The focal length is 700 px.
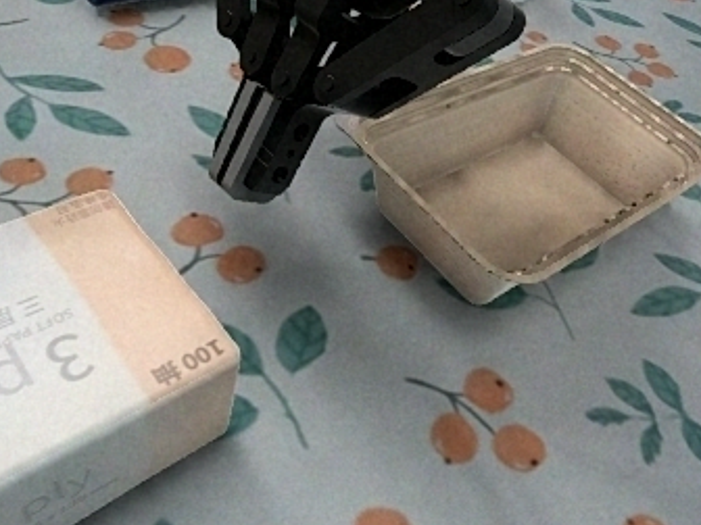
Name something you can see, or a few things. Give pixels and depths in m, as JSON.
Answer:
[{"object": "beige box", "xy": [495, 159], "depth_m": 0.412}]

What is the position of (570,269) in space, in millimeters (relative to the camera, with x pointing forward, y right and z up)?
(367, 116, -3)

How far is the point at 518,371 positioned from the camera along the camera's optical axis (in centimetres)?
31.8

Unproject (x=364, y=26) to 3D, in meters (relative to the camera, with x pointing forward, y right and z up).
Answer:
(0.217, 0.004, 0.075)

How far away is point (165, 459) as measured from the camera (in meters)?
0.248

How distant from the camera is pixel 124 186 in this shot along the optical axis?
1.127 ft

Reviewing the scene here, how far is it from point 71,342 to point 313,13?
4.94 inches

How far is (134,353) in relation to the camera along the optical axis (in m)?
0.221

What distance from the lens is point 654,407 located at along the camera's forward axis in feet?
1.052

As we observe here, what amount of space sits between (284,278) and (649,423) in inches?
6.96

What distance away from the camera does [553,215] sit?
1.274 ft

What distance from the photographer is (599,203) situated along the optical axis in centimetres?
40.3

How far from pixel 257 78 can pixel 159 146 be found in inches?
6.10

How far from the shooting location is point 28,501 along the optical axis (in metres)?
0.205

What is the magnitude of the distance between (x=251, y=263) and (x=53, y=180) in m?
0.107
